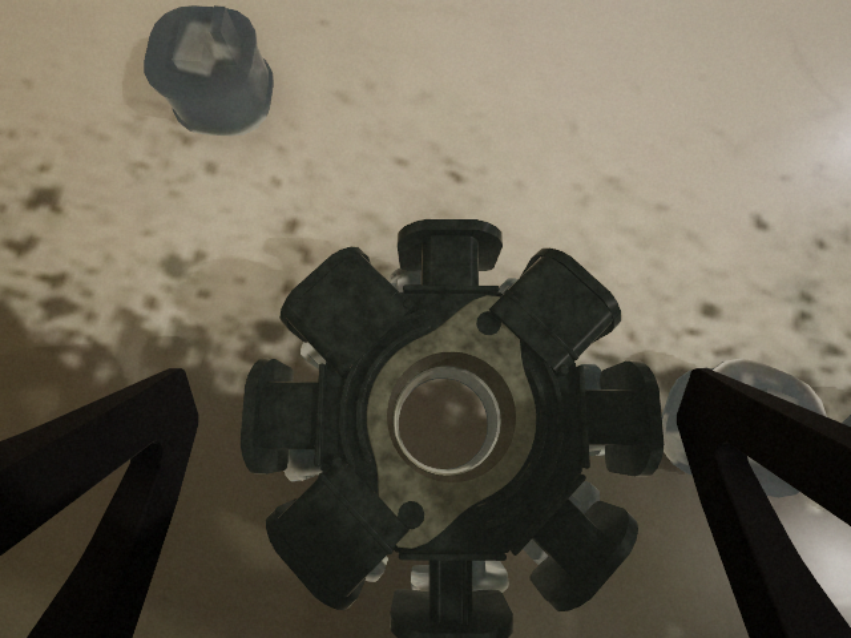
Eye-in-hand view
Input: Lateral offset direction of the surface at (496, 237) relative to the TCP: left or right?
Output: right
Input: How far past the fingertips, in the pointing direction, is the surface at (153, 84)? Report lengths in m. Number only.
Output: 0.081
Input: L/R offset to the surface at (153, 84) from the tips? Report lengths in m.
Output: left: 0.080
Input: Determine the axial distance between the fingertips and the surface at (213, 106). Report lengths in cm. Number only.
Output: 8.3
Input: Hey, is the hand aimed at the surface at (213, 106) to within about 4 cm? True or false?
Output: False
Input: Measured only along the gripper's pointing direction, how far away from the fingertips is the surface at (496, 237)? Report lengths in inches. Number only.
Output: 0.7
